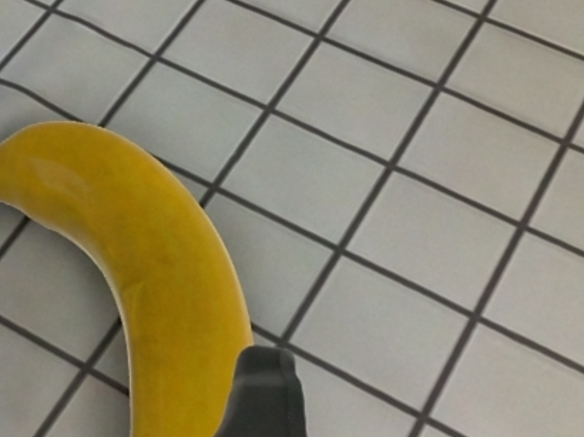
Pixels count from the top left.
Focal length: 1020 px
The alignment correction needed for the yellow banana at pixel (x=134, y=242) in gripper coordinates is 60 millimeters left and 47 millimeters down.
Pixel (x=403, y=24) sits 286 millimeters from the gripper's fingertips.
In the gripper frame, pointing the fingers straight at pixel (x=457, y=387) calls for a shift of 38 millimeters right and 93 millimeters down.
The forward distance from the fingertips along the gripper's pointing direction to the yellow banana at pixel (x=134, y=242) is 169 millimeters.
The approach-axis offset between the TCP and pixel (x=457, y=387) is 167 millimeters.
